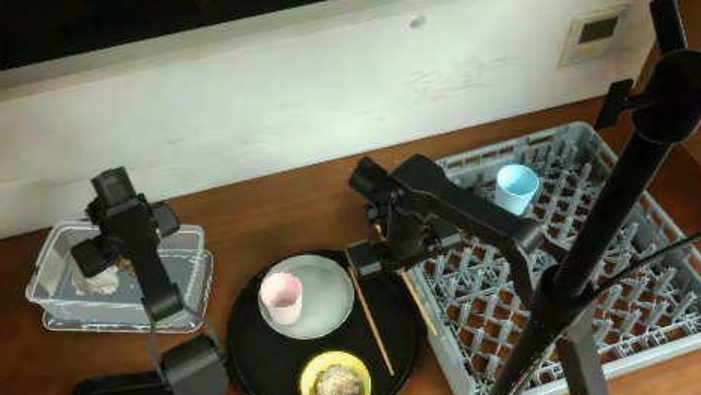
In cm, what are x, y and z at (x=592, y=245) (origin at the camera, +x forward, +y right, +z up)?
(35.7, 13.2, -2.7)

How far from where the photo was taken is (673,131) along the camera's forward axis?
277 millimetres

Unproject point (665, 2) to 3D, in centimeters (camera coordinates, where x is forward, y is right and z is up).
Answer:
(27.8, 13.2, 8.2)

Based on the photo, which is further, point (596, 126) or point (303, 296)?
point (303, 296)

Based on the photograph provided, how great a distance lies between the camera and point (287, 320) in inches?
45.42

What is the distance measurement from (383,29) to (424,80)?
0.180m

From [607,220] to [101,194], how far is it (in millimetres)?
812

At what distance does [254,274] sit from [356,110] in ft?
1.361

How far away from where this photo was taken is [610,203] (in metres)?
0.329

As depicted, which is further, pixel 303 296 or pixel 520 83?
pixel 520 83

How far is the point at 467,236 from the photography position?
1.312 meters

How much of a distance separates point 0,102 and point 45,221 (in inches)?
13.30

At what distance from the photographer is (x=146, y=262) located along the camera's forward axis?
32.28 inches

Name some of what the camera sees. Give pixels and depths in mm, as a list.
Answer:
- yellow bowl (311, 371): 1090 mm

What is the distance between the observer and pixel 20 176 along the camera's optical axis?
120.8cm

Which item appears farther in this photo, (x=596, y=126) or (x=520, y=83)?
(x=520, y=83)

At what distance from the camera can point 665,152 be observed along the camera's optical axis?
0.295 m

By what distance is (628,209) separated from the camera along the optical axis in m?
0.329
